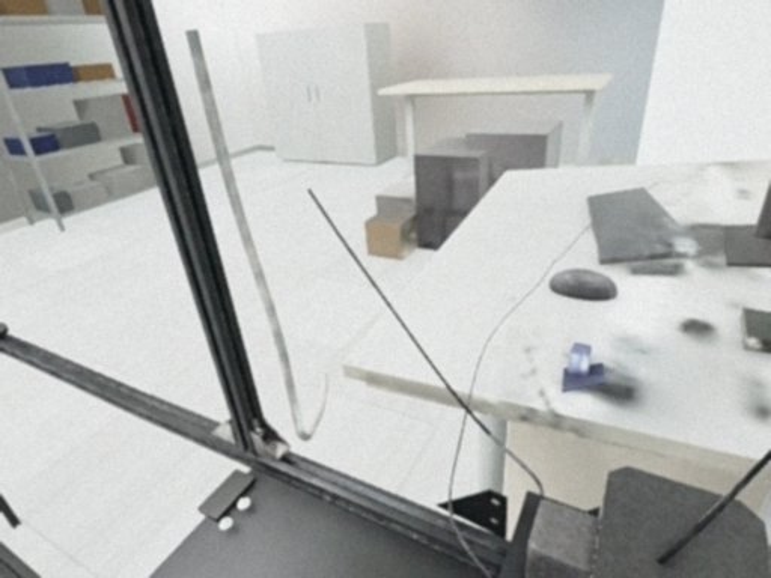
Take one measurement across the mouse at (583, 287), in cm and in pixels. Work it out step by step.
Real size ≈ 5.0 cm
Edge pixels: (583, 267), (583, 300)
Size in the image = 300 − 267 = 33 px
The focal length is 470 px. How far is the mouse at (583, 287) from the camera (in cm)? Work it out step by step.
Distance from the camera = focal length × real size / size in the image = 470 × 5.0 / 33 = 71.2 cm
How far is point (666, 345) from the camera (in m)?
0.60
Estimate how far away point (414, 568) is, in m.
0.33
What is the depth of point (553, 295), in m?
0.73
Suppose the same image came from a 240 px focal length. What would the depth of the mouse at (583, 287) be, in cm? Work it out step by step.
Distance from the camera = focal length × real size / size in the image = 240 × 5.0 / 33 = 36.4 cm
